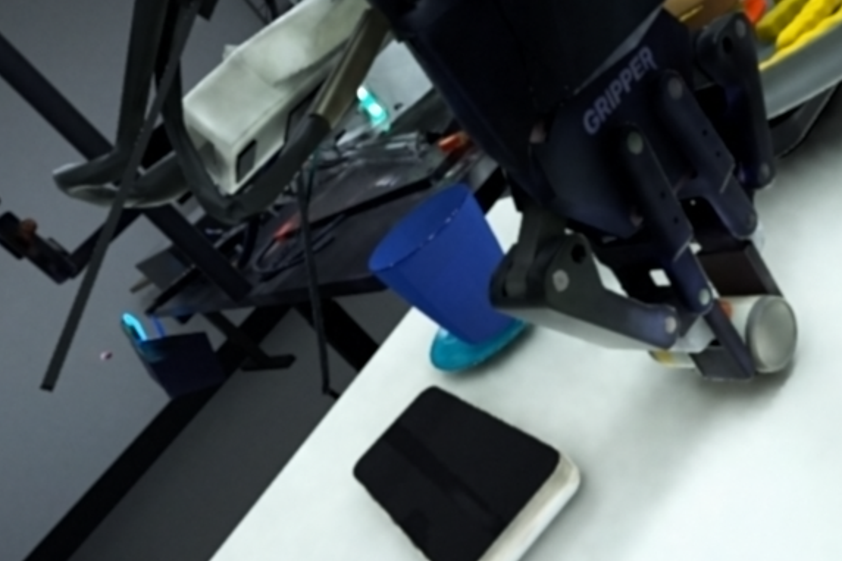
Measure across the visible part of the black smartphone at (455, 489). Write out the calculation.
True span ≈ 7.1 cm
Edge pixels: (410, 542), (512, 425)
Span in the image = √((512 - 410)² + (542 - 425)²) = 155 px
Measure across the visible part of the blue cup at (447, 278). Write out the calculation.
True span ≈ 6.5 cm
Edge pixels: (417, 309), (493, 233)
Span in the image = √((493 - 417)² + (309 - 233)²) = 107 px
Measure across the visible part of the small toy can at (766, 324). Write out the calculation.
True span ≈ 2.9 cm
Edge pixels: (751, 296), (787, 363)
Span in the image = √((787 - 751)² + (363 - 296)²) = 76 px
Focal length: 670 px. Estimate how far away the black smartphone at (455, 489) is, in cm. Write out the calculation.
Distance from the camera = focal length × true span / span in the image = 670 × 7.1 / 155 = 30.7 cm
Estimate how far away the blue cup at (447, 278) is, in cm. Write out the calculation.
Distance from the camera = focal length × true span / span in the image = 670 × 6.5 / 107 = 40.7 cm
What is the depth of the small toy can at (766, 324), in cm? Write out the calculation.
Distance from the camera = focal length × true span / span in the image = 670 × 2.9 / 76 = 25.6 cm
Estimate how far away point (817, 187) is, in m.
0.320
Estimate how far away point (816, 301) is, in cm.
26.8
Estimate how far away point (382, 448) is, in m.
0.379
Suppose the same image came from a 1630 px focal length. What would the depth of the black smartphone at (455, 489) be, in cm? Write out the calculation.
Distance from the camera = focal length × true span / span in the image = 1630 × 7.1 / 155 = 74.7 cm
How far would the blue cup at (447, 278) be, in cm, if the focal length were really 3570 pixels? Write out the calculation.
Distance from the camera = focal length × true span / span in the image = 3570 × 6.5 / 107 = 216.9 cm
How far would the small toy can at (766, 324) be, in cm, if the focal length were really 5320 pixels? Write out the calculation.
Distance from the camera = focal length × true span / span in the image = 5320 × 2.9 / 76 = 203.0 cm
